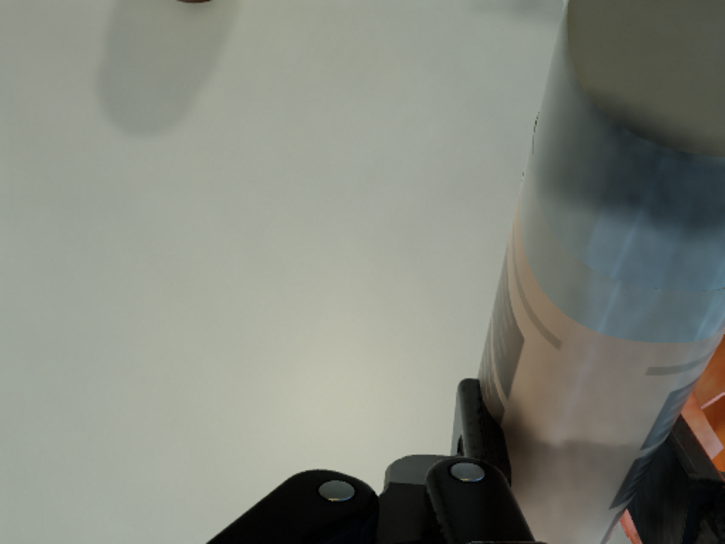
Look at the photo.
1. Need the camera-distance difference: the white cylindrical container seen at (592, 370) minus the spot at (654, 138). I need it in mm.
Estimated 28 mm.
2. At what distance from the camera does the spot at (698, 235) appear, in mm?
I'd estimate 98 mm.
3. What's the camera's distance to the spot at (309, 85), in mm?
The spot at (309, 85) sits about 320 mm away.
4. What's the spatial distance between the white cylindrical container seen at (592, 370) and the spot at (717, 55), in mm?
approx 44 mm
5. So how far away from us is the spot at (381, 23) in this picture, in mm?
The spot at (381, 23) sits about 314 mm away.
6. Distance from the spot at (381, 23) to the spot at (698, 235), in mm?
Looks like 234 mm.
7. I need the actual distance from the spot at (138, 452) to the spot at (654, 138), not the on-screen one. I need it in mm.
My estimate is 281 mm.
8. Taking depth into account, what's the distance between the spot at (309, 85) and the spot at (251, 217), in mm?
Looks like 53 mm.
